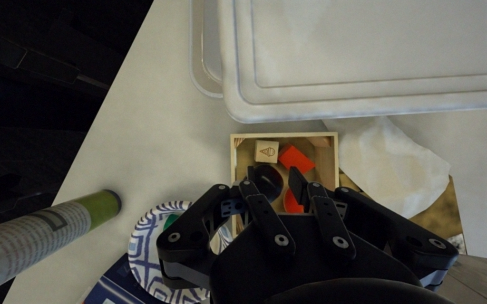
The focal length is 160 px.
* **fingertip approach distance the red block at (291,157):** 5.1 cm
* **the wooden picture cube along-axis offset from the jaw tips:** 5.1 cm
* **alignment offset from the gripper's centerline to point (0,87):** 38.1 cm to the left, 9.2 cm up
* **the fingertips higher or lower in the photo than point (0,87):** lower
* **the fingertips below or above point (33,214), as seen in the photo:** above
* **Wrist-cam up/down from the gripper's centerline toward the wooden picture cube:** up
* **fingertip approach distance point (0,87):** 9.2 cm
